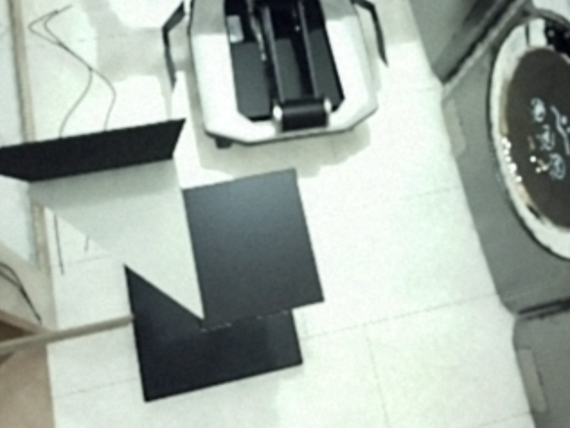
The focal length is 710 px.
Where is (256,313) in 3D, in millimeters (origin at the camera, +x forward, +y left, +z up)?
(1241, 46, -166)

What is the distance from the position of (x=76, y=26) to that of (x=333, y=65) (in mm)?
800

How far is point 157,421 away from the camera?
6.290ft

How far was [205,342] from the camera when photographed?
1.914 meters

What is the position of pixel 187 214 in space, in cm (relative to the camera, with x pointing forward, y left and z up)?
(126.8, 16.8, 0.2)

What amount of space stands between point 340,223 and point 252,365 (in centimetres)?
47.5

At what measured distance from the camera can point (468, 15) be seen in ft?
6.116

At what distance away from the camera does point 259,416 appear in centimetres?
194.6

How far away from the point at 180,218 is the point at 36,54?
1121 mm

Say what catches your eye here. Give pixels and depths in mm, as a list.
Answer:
- laptop cart (204,324): 1228 mm

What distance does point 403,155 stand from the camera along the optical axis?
2162 mm

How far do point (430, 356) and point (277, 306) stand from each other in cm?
92.0

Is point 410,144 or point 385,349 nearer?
point 385,349

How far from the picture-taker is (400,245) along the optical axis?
2095 millimetres

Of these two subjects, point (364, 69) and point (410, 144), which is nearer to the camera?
point (364, 69)

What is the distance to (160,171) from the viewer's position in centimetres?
127.8

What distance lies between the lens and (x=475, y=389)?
6.633 ft
